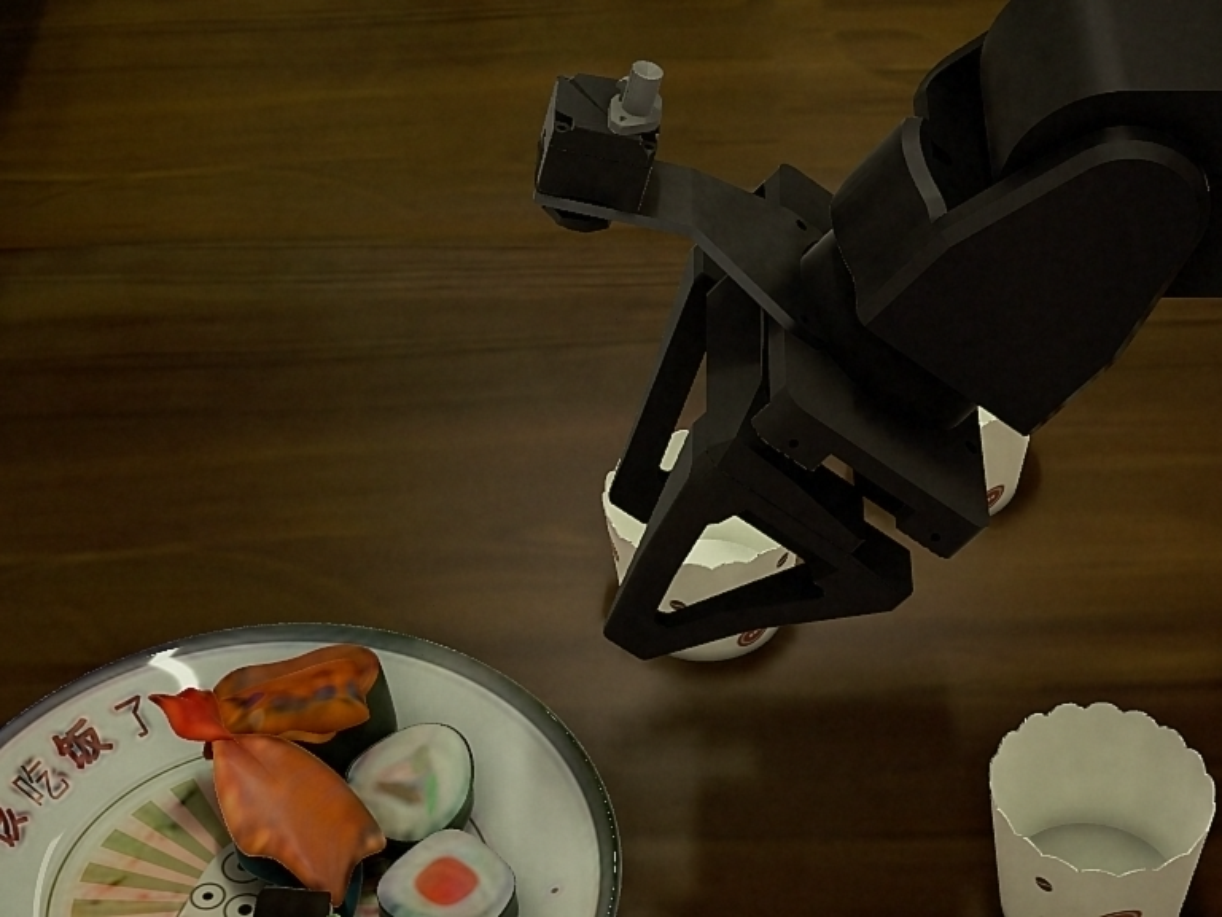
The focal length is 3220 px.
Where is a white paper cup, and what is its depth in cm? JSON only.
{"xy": [1120, 807], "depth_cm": 88.5}
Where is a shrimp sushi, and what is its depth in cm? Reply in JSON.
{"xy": [274, 820], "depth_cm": 85.6}
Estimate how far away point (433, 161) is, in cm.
115.0
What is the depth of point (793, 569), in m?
0.811
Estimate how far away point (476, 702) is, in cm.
91.1
